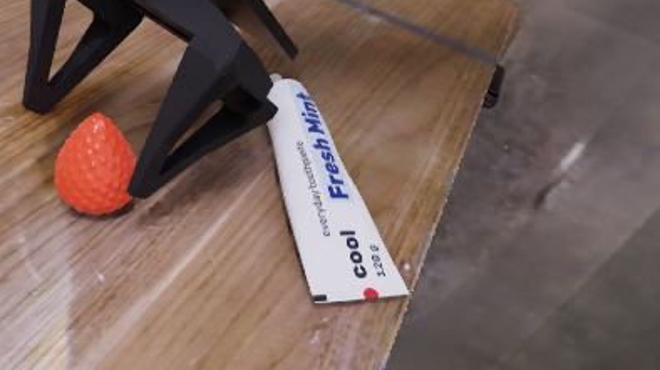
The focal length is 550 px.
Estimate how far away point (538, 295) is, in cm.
92.4
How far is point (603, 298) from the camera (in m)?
0.872
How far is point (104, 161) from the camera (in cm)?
25.9
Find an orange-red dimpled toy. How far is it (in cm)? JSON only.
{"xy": [109, 169], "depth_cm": 26.2}
